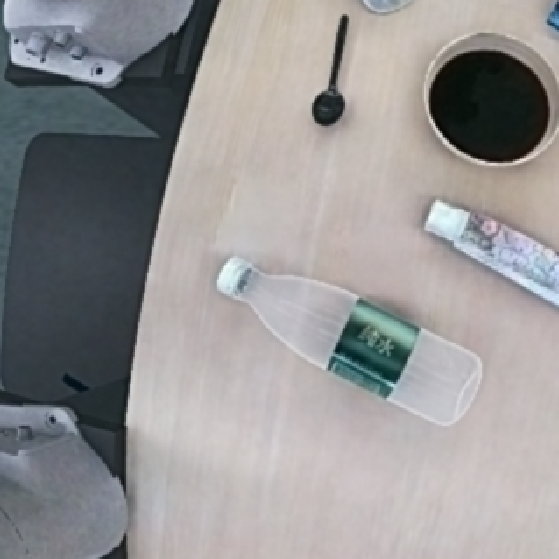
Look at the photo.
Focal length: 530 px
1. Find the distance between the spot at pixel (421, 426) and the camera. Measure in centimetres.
Somewhere near 44 centimetres.
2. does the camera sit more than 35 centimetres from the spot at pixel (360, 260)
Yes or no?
yes
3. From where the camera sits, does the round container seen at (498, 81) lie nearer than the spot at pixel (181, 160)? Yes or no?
yes
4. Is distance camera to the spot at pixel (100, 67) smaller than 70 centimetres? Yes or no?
yes
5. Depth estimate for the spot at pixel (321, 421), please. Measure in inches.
About 18 inches from the camera.
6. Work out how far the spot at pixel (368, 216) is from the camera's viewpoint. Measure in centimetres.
45 centimetres or so.
